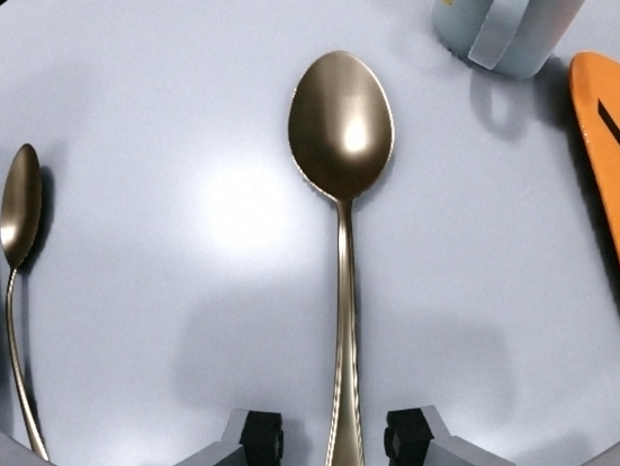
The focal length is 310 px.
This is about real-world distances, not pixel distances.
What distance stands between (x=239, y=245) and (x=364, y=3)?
6.71 inches

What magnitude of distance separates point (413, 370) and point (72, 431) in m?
0.15

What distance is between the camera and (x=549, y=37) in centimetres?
10.1

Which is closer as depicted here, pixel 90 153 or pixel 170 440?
pixel 170 440

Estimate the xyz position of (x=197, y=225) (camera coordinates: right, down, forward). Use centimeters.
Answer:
(-4.6, -0.3, 11.9)

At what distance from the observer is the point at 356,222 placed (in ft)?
0.39

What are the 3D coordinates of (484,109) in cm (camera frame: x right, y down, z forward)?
(9.0, -6.2, 13.2)

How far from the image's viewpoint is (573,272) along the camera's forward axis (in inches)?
4.17

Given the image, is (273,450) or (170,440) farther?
(170,440)

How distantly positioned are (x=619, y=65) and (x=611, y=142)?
10.3cm

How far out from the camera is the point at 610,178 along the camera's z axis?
0.348 feet

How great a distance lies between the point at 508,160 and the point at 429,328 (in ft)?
0.29

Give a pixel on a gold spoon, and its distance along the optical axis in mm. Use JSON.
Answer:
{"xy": [335, 116], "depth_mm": 128}

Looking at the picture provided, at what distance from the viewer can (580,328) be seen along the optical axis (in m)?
0.10

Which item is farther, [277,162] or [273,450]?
[277,162]

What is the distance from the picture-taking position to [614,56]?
15.3 cm

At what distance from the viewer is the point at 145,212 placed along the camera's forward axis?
122 millimetres

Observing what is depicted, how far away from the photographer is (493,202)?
117mm
